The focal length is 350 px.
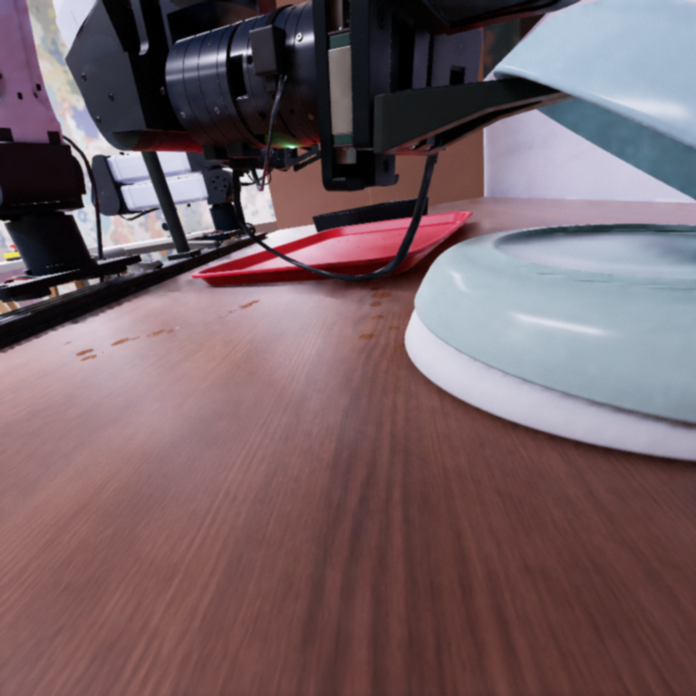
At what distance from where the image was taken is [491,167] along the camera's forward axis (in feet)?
3.875

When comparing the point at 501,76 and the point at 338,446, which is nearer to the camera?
the point at 338,446

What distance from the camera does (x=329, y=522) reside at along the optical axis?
8.7 centimetres

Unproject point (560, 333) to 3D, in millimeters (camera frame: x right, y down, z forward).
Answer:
(60, -4, 97)

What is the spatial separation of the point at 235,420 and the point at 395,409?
2.52 inches

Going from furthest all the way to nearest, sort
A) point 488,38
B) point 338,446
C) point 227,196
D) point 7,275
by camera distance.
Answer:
point 7,275
point 488,38
point 227,196
point 338,446

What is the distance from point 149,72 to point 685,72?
24.2 centimetres

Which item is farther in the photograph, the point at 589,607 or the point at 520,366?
the point at 520,366

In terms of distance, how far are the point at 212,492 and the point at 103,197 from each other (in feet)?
3.079

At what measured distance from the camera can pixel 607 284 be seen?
0.340 ft

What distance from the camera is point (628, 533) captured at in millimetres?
73

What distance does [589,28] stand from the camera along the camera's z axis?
3.42 inches

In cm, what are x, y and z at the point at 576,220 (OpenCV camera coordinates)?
(30.3, -16.8, 45.6)

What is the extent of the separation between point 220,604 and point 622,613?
7.6 cm

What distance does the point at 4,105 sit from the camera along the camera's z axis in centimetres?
30.3

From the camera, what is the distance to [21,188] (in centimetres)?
34.0

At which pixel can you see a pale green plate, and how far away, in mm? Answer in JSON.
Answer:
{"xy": [589, 293], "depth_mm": 99}

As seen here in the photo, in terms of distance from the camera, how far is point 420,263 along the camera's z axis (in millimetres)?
362
